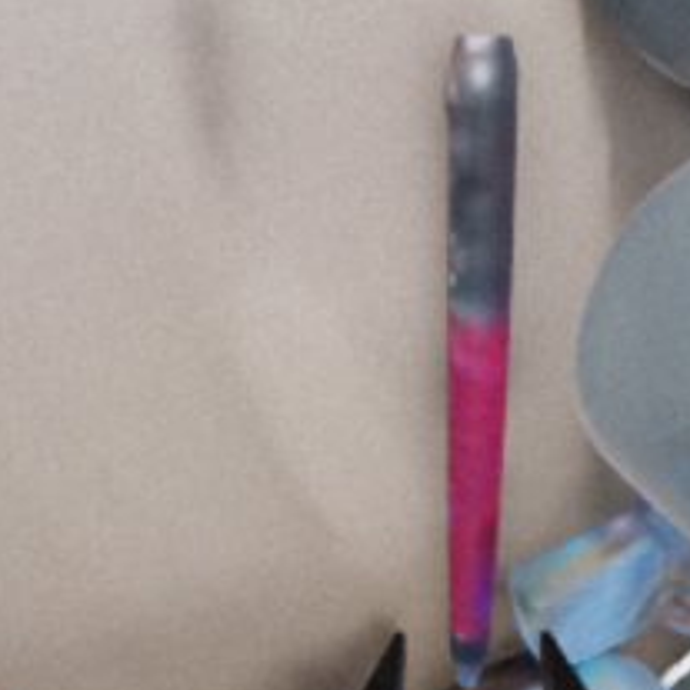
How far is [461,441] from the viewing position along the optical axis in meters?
0.101

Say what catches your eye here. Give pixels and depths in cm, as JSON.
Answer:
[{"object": "light blue packet", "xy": [598, 608], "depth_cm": 13.1}, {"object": "pink pen", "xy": [478, 265], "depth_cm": 8.5}]

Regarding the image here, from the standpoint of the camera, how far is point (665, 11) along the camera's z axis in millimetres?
67

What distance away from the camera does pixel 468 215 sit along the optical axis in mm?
82

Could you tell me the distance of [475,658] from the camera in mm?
134

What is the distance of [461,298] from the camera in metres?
0.089

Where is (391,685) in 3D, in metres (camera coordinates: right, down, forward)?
(0.005, 0.059, 0.097)

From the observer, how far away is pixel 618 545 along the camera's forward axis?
12.9 cm

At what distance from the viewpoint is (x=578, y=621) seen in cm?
13.0

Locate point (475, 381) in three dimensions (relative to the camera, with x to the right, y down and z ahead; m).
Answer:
(0.020, 0.006, 0.094)

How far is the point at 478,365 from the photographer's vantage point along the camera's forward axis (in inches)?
3.66

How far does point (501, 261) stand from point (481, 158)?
1.6cm
